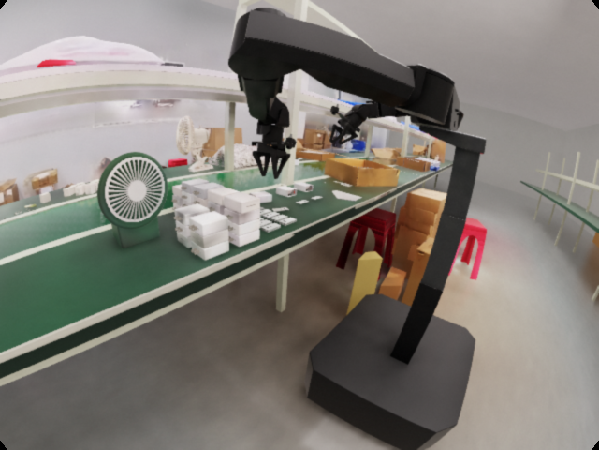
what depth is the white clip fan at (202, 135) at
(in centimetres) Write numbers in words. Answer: one hundred twenty-nine centimetres
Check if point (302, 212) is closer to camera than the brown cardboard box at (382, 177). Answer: yes
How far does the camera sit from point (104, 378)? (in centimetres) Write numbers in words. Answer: seventy-six centimetres
